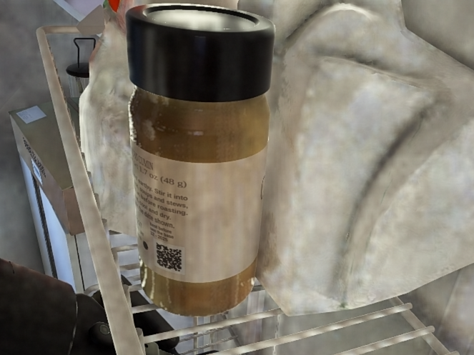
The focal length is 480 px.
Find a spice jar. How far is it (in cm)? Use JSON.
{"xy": [189, 208], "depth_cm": 14.8}
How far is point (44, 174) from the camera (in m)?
1.05
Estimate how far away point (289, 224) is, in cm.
16.7
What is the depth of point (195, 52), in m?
0.12
